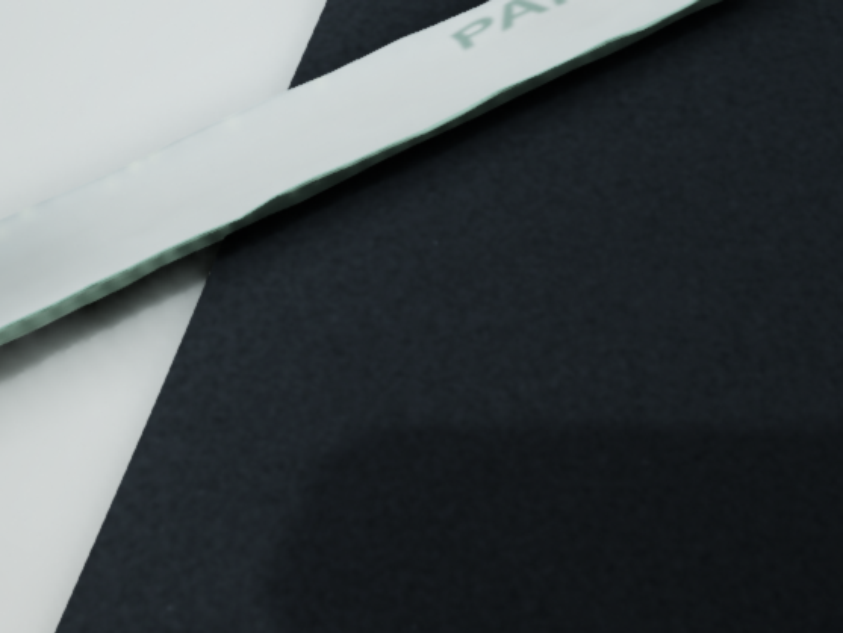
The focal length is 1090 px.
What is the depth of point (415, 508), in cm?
11.7
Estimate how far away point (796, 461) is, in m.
0.119
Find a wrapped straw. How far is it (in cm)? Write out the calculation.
Position in the image: (262, 162)
Edges: (269, 98), (315, 195)
Span in pixels = sqrt((315 - 269)**2 + (195 - 98)**2) = 107 px
Real span ~ 1.2 cm
Depth = focal length * real span / span in pixels = 1090 * 1.2 / 107 = 12.2 cm
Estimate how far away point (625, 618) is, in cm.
11.3
